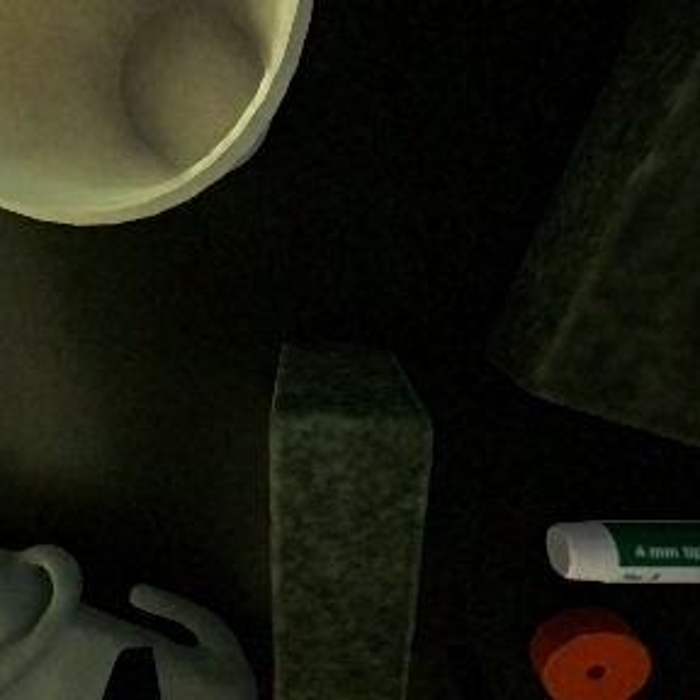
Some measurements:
Looking down the gripper's axis, the fingertips are behind the orange disc at (591, 635) by 1.4 inches.
The lateral move that lines the hand up with the orange disc at (591, 635) is 3.8 inches to the right.
The point at (275, 324) is located 3.2 inches from the end effector's fingertips.
Along the gripper's pointing direction, the marker at (645, 557) lies ahead of the fingertips by 1.2 inches.
Centering the claw on the marker at (645, 557) means moving it 4.0 inches to the right and 0.0 inches up.
